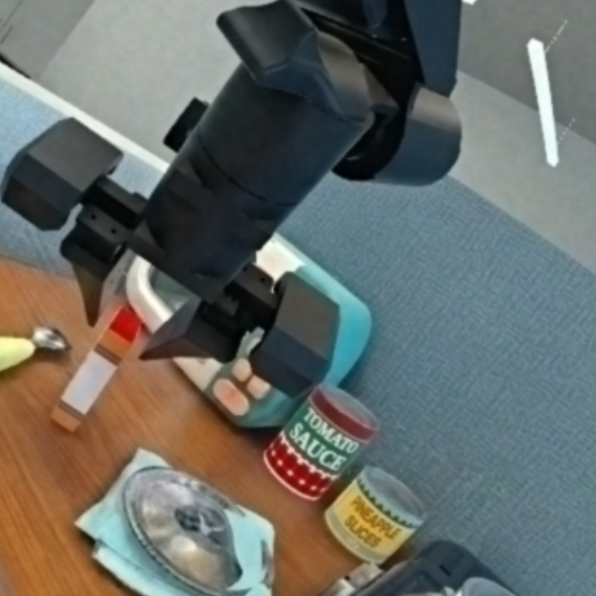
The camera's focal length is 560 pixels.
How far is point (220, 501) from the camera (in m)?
0.332
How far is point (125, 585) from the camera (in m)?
0.233
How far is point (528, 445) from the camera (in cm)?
46.4
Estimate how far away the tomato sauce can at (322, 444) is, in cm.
47.7
